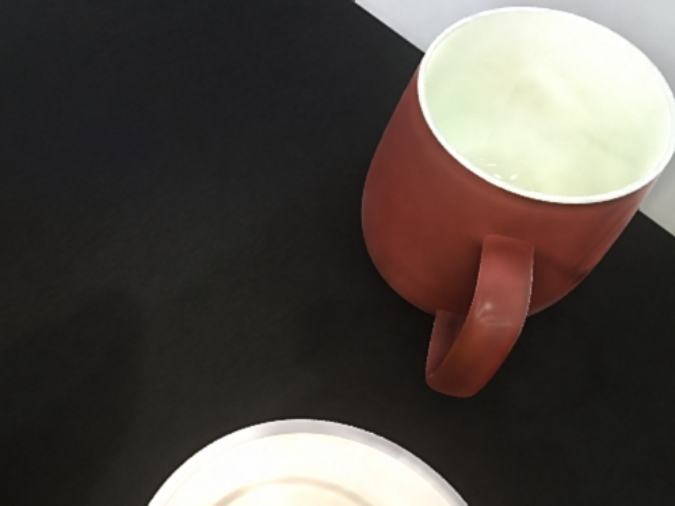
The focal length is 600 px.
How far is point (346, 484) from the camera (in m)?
0.15
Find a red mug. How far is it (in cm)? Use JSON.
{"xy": [522, 140], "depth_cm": 25.6}
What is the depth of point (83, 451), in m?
0.23
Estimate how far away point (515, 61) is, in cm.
22.4
